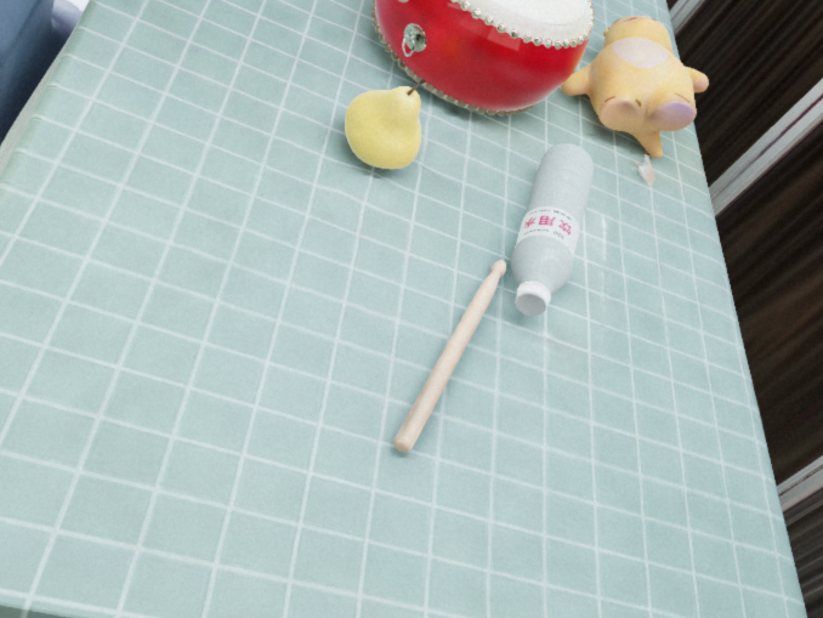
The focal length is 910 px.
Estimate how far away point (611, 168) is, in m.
1.084
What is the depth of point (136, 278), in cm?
67.7
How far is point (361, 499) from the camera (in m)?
0.662
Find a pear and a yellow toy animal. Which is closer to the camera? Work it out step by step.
Pear: at (390, 113), depth ≈ 82.6 cm
Yellow toy animal: at (663, 94), depth ≈ 106.6 cm
Depths: 82.6 < 106.6
Closer: pear
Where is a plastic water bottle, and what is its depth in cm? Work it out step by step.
Position in the image: (556, 180)
Endpoints: (525, 212), (581, 229)
Span in the image = √((581 - 525)² + (229 - 212)²) = 59 px
Actual span ≈ 5.7 cm
Depth = focal length × actual span / span in the image = 910 × 5.7 / 59 = 87.9 cm
